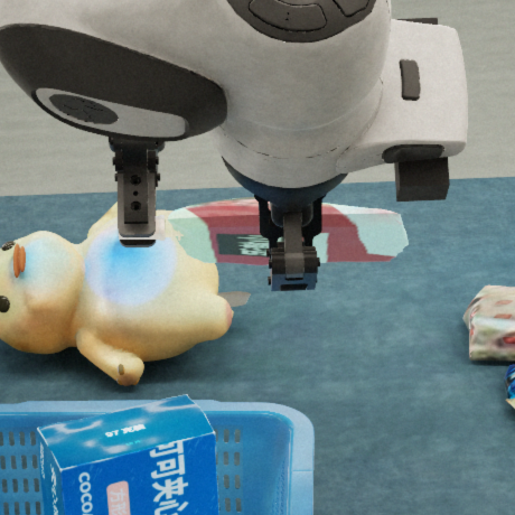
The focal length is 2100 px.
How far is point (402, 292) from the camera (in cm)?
180.2
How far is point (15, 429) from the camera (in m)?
1.444
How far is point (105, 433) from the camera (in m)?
1.230
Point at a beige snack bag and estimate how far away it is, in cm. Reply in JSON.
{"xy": [507, 324], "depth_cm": 168.6}
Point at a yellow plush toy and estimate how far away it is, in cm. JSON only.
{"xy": [87, 303], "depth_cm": 165.5}
